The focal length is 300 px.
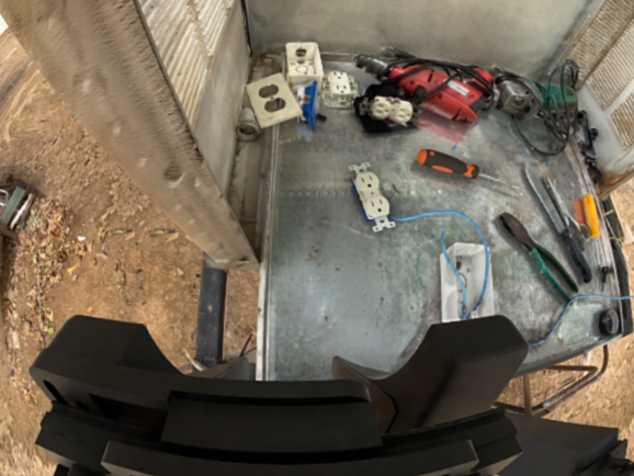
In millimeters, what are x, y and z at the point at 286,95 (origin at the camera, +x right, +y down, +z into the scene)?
(-49, -233, 455)

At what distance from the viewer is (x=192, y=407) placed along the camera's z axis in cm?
3.5

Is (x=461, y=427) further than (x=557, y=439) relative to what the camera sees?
No

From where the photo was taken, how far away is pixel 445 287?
1.245 feet

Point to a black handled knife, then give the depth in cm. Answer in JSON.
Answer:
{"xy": [556, 221], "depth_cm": 44.3}

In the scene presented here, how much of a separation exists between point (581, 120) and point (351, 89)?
600mm

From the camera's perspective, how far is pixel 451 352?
0.046m

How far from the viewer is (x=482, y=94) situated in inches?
19.12

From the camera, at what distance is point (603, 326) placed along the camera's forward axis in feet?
1.226

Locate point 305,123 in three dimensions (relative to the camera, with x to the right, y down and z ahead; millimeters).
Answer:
(-18, -188, 470)

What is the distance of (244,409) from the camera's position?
3.6 cm

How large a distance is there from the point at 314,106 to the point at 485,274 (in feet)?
1.191

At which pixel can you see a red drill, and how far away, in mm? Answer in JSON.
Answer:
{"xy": [416, 81], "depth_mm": 463}

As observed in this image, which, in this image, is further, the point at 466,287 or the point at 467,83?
the point at 467,83

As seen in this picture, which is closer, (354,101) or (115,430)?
(115,430)

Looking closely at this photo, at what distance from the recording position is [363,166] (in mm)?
430

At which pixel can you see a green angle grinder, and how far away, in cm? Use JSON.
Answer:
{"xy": [541, 99], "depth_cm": 45.3}

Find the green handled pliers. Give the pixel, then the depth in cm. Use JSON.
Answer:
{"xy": [516, 227], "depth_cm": 42.1}

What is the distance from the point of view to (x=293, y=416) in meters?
0.036

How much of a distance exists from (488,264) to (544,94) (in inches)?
17.06

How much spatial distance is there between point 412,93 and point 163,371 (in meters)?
0.543

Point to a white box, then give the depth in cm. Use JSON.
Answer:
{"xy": [302, 65], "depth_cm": 52.2}
